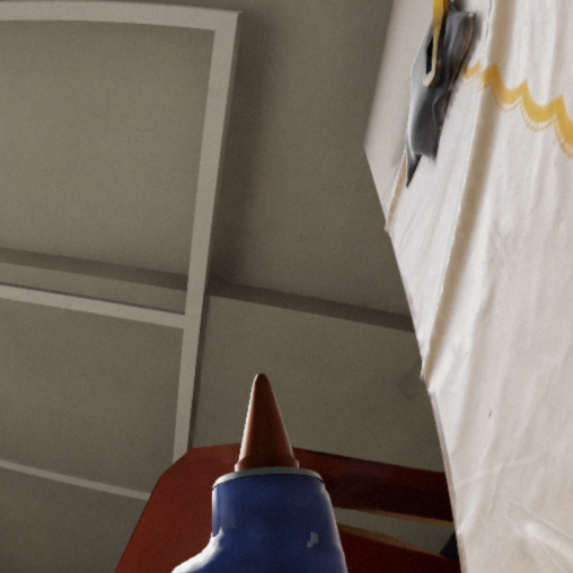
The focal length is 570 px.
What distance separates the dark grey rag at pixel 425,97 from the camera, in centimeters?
56.8cm from the camera.
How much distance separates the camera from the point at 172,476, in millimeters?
It's about 665mm away.
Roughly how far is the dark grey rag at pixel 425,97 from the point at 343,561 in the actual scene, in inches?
Best guess: 21.5in.
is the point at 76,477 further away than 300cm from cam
No.
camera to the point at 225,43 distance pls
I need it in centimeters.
It's about 106.3cm away.
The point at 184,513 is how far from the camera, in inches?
Roughly 24.3in from the viewpoint.
